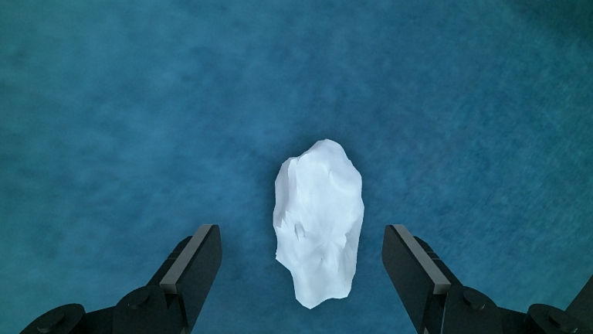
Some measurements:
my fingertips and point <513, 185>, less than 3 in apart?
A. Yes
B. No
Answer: B. No
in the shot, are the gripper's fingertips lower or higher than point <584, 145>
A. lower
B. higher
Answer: A. lower
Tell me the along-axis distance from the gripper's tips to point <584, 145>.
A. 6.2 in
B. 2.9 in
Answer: B. 2.9 in
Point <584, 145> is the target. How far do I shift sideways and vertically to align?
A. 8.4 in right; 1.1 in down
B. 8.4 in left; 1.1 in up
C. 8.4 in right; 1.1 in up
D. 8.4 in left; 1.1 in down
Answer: C. 8.4 in right; 1.1 in up
